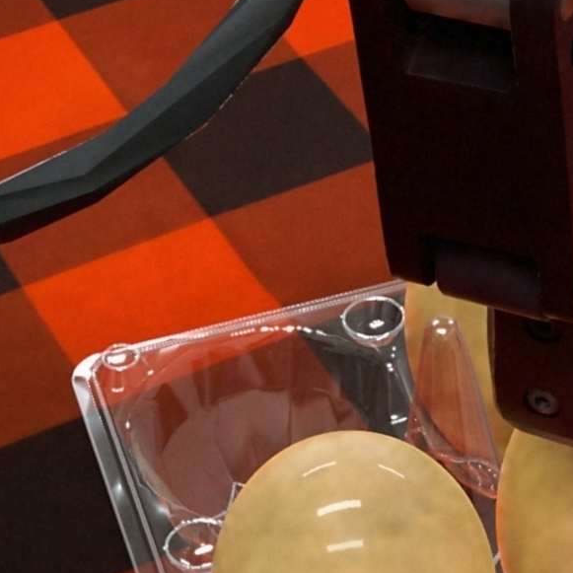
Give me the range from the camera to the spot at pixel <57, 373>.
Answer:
In camera coordinates, the spot at pixel <57, 373> has a depth of 52.1 cm.
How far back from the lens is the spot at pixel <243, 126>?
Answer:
The spot at pixel <243, 126> lies at roughly 57.4 cm from the camera.
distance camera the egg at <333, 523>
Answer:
By my estimate, the egg at <333, 523> is 39.9 cm from the camera.
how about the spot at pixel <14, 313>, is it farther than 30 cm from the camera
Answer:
Yes.
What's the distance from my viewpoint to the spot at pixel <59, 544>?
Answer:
From where the picture was taken, the spot at pixel <59, 544> is about 48.7 cm away.
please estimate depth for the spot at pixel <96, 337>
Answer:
In camera coordinates, the spot at pixel <96, 337> has a depth of 52.8 cm.
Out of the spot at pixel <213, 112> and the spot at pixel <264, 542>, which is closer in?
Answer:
The nearer to the camera, of the spot at pixel <213, 112> and the spot at pixel <264, 542>, is the spot at pixel <213, 112>.
